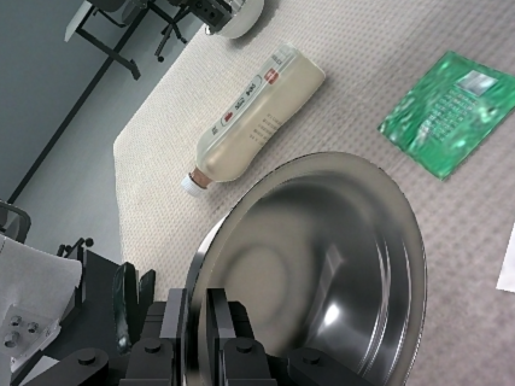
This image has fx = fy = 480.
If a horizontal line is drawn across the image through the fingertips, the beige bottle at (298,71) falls above it.
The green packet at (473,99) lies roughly 0.30 m from the fingertips.
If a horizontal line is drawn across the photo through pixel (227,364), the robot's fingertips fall above it.
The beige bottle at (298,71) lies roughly 0.40 m from the fingertips.
